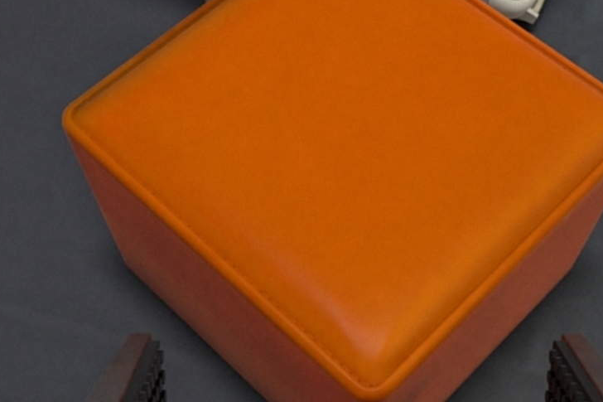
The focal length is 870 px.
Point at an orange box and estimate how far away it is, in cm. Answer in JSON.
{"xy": [431, 126], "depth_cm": 19.7}
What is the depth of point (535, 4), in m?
0.302
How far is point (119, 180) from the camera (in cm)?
19.7
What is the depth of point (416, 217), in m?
0.187
